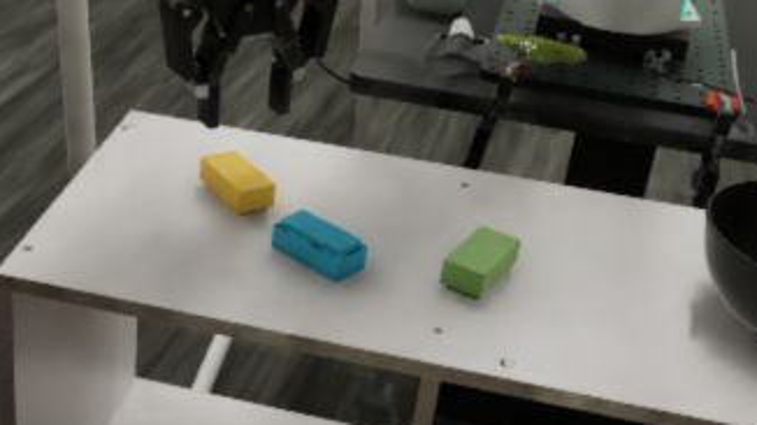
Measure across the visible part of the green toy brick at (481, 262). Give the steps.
Actual size ≈ 3.7 cm
Edge pixels: (462, 243), (499, 280)
Apparent size = √((499 − 462)² + (280 − 243)²) = 52 px
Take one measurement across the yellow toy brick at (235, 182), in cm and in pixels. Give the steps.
Actual size ≈ 3.8 cm
Edge pixels: (221, 199), (252, 165)
Apparent size = √((252 − 221)² + (199 − 165)²) = 46 px
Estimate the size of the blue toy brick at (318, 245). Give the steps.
Actual size ≈ 7.4 cm
Edge pixels: (274, 223), (364, 268)
Apparent size = √((364 − 274)² + (268 − 223)²) = 101 px
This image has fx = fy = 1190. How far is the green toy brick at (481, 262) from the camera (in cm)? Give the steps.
Depth = focal length × actual size ÷ apparent size = 1190 × 3.7 ÷ 52 = 84.7 cm
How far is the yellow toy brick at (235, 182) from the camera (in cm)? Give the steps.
Depth = focal length × actual size ÷ apparent size = 1190 × 3.8 ÷ 46 = 98.3 cm
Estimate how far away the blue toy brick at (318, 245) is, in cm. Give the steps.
Depth = focal length × actual size ÷ apparent size = 1190 × 7.4 ÷ 101 = 87.2 cm
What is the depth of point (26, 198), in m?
2.66
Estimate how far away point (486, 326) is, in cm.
81.1
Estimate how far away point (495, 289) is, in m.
0.85
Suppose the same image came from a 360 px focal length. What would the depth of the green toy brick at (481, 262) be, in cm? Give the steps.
Depth = focal length × actual size ÷ apparent size = 360 × 3.7 ÷ 52 = 25.6 cm
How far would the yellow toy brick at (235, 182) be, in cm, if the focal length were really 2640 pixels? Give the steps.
Depth = focal length × actual size ÷ apparent size = 2640 × 3.8 ÷ 46 = 218.1 cm
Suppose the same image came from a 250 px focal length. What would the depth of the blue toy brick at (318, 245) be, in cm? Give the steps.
Depth = focal length × actual size ÷ apparent size = 250 × 7.4 ÷ 101 = 18.3 cm
